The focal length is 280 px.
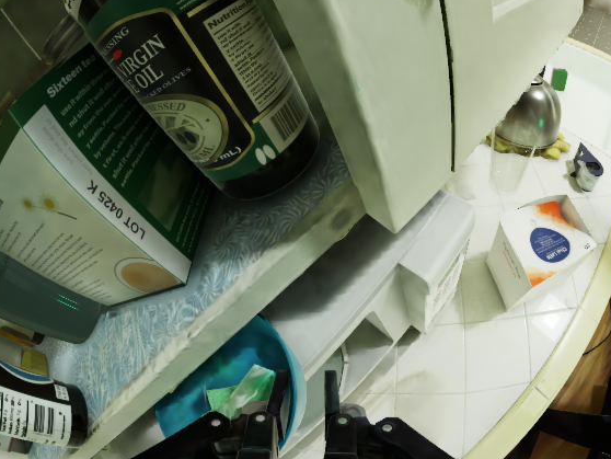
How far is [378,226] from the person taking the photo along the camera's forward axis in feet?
0.71

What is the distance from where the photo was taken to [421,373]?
1.171ft

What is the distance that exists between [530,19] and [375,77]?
0.15m

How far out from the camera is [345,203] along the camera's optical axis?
120 mm

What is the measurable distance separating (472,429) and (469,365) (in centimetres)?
10.5

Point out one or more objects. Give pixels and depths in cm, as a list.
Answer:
- dark sauce bottle [66, 404]: 9.9 cm
- drinking glass [508, 161]: 36.0 cm
- olive oil bottle [203, 62]: 7.6 cm
- white box [516, 255]: 27.3 cm

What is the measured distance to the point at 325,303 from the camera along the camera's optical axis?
200mm

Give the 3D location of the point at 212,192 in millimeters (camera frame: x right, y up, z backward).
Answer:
(-54, 22, -154)

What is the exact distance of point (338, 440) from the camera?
0.08m

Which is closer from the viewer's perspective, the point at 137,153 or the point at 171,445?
the point at 171,445

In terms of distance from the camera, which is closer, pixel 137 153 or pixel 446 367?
pixel 137 153

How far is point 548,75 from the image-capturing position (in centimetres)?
73.8

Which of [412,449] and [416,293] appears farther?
[416,293]

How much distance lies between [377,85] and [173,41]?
6.5cm

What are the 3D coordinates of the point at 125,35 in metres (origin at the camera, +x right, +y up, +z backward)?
(-0.059, 0.062, -0.060)

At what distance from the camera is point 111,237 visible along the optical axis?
9.4 cm

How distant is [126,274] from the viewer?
0.11m

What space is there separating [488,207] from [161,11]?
21.69 inches
